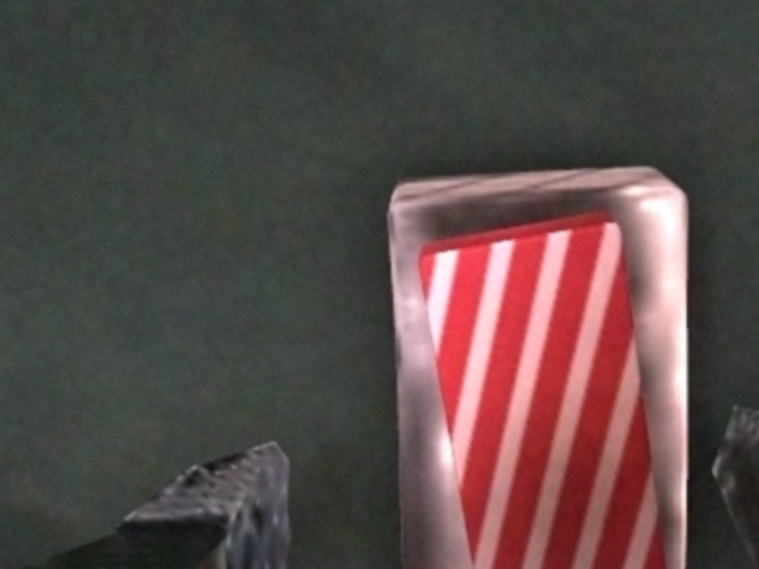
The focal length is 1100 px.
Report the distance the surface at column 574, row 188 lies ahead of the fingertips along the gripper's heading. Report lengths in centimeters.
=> Close to 1.3 cm.
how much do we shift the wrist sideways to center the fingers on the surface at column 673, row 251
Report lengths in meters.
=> Probably 0.021 m right.
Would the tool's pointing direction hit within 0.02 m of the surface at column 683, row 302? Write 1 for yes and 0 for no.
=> 0
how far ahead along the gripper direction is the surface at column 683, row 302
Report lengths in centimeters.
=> 0.7 cm more.
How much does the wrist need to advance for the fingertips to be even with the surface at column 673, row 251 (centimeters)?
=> About 0.9 cm, forward only.
